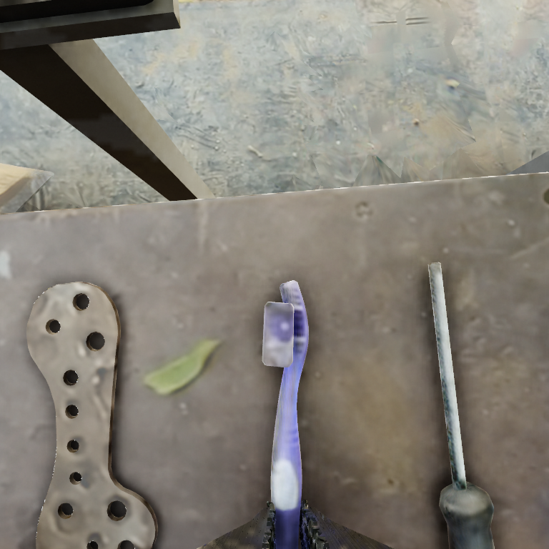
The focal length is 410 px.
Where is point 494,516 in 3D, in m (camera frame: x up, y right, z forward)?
(-0.106, 0.096, 0.181)

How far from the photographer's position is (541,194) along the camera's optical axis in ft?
0.615

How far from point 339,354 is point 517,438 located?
0.282ft

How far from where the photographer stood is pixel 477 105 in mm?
906

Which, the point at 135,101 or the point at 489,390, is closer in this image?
the point at 489,390

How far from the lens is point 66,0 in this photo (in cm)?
18.9

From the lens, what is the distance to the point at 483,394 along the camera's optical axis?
18.4 centimetres

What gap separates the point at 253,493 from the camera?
186 mm

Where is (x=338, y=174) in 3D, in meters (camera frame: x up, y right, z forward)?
(0.214, 0.137, 0.887)

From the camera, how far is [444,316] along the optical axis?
17.2cm

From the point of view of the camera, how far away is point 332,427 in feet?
0.611

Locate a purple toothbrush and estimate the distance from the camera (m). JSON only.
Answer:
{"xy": [285, 327], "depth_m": 0.159}

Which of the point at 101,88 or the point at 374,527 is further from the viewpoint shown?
the point at 101,88

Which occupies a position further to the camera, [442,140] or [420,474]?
[442,140]

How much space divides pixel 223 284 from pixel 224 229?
26 mm

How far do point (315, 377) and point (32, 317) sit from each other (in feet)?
0.437

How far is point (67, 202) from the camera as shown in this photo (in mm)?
870

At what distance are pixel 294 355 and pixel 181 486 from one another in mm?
85

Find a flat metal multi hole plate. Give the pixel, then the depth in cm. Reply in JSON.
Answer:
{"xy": [43, 349], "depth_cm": 19.0}
